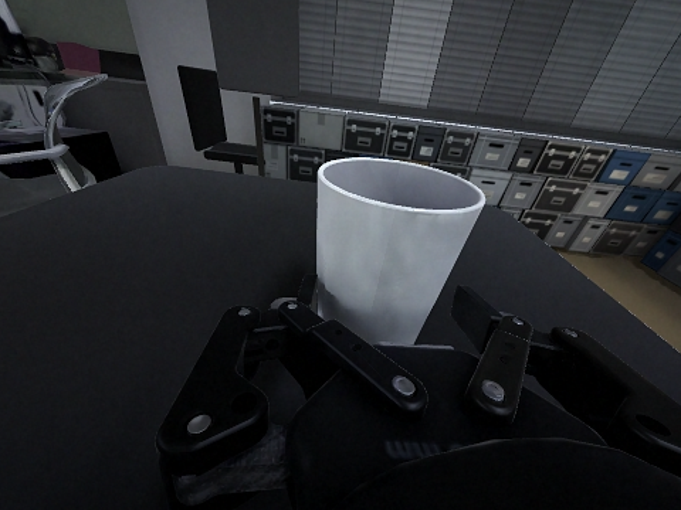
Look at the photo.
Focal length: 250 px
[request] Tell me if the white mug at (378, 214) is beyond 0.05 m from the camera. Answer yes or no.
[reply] yes
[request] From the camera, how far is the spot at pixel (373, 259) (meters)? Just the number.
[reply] 0.112
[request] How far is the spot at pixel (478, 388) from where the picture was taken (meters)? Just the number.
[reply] 0.069
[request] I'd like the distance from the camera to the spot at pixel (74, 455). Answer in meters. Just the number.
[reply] 0.126
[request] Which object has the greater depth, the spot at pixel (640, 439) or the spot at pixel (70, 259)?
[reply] spot at pixel (70, 259)
